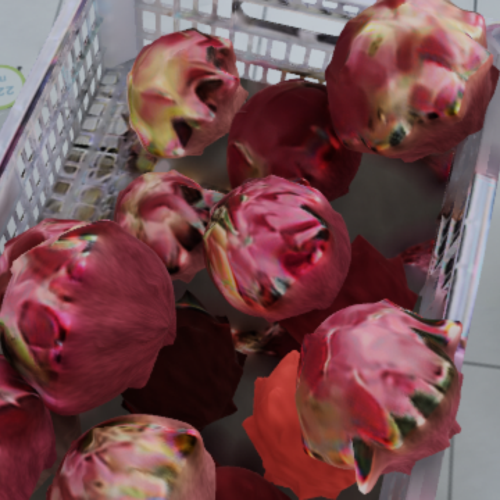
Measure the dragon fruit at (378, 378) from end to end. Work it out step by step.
Real size ≈ 10.2 cm
Edges: (373, 484), (383, 300)
Size in pixels = √((383 - 373)² + (484 - 300)²) = 184 px
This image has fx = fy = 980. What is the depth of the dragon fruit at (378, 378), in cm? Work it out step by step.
Distance = focal length · real size / size in pixels = 980 · 10.2 / 184 = 54.3 cm
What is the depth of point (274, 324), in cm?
72.9
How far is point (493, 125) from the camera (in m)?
0.660
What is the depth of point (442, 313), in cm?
64.2
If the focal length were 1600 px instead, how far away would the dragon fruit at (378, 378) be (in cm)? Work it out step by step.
Distance = focal length · real size / size in pixels = 1600 · 10.2 / 184 = 88.7 cm
